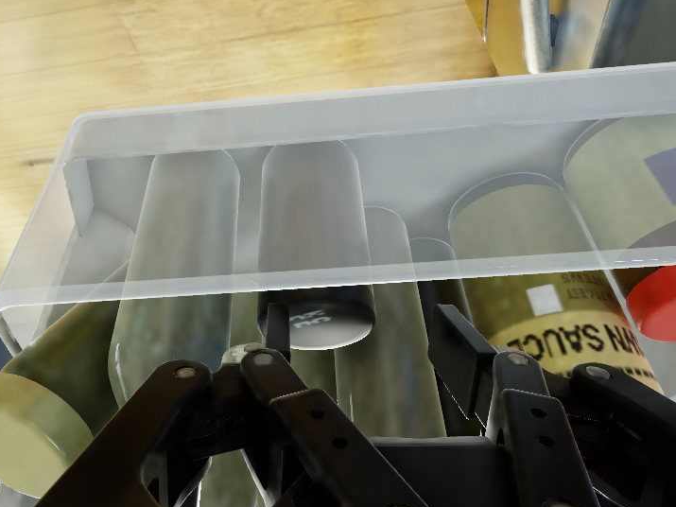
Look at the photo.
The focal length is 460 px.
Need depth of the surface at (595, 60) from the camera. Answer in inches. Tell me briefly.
In camera coordinates, the surface at (595, 60) has a depth of 11.4 inches.
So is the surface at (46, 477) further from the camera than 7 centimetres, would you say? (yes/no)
yes
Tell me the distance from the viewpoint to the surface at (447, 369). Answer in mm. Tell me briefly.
Seen from the camera, the surface at (447, 369) lies at a depth of 153 millimetres.
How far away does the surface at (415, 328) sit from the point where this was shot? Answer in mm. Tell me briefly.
The distance between the lens and the surface at (415, 328) is 226 millimetres.
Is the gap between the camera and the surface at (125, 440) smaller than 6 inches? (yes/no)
yes
